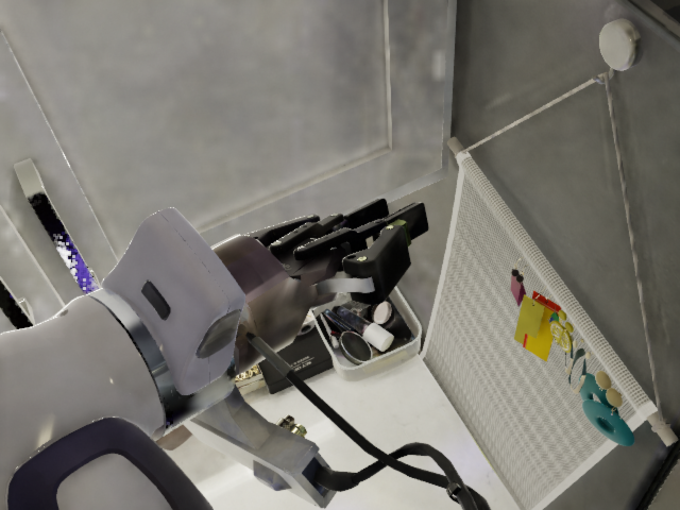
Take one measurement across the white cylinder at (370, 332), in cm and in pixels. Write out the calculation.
Physical size ~ 10.7 cm
Endpoints: (337, 310), (390, 345)
Size in pixels = sqrt((390 - 337)**2 + (345 - 310)**2) = 64 px
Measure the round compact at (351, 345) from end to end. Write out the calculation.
Physical size ~ 5.9 cm
Endpoints: (341, 334), (367, 361)
Size in pixels = sqrt((367 - 341)**2 + (361 - 334)**2) = 37 px
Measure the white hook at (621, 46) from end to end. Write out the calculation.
Physical size ~ 3.2 cm
Endpoints: (614, 21), (628, 68)
Size in pixels = sqrt((628 - 614)**2 + (68 - 21)**2) = 49 px
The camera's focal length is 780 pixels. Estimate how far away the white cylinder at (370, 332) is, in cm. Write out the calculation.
Distance from the camera = focal length * physical size / size in pixels = 780 * 10.7 / 64 = 130.4 cm
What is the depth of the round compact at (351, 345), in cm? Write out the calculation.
Distance from the camera = focal length * physical size / size in pixels = 780 * 5.9 / 37 = 124.4 cm
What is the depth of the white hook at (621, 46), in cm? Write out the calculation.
Distance from the camera = focal length * physical size / size in pixels = 780 * 3.2 / 49 = 50.9 cm
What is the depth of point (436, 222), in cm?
100.7
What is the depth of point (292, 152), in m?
0.695
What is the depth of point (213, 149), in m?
0.648
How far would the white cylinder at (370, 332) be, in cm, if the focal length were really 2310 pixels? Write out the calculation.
Distance from the camera = focal length * physical size / size in pixels = 2310 * 10.7 / 64 = 386.2 cm
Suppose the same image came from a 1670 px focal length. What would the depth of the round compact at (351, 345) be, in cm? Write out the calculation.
Distance from the camera = focal length * physical size / size in pixels = 1670 * 5.9 / 37 = 266.3 cm
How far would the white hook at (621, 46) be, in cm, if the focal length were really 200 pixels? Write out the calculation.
Distance from the camera = focal length * physical size / size in pixels = 200 * 3.2 / 49 = 13.1 cm
